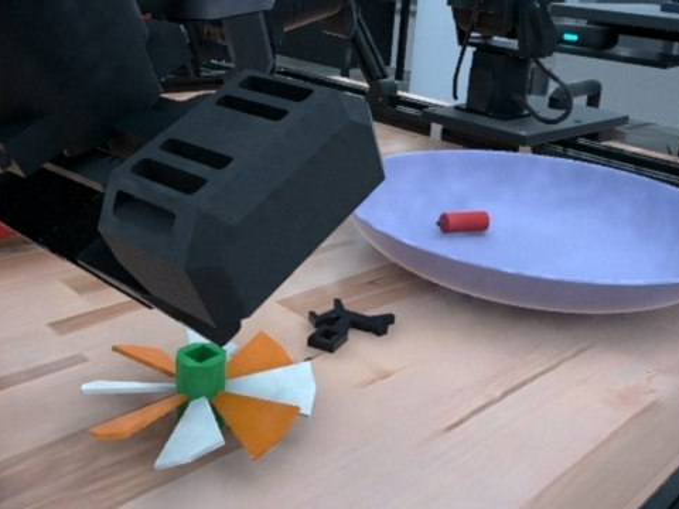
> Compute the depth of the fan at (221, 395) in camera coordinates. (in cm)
about 28.3 centimeters
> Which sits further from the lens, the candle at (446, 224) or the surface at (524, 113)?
the surface at (524, 113)
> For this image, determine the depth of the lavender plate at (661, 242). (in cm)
about 49.8 centimeters
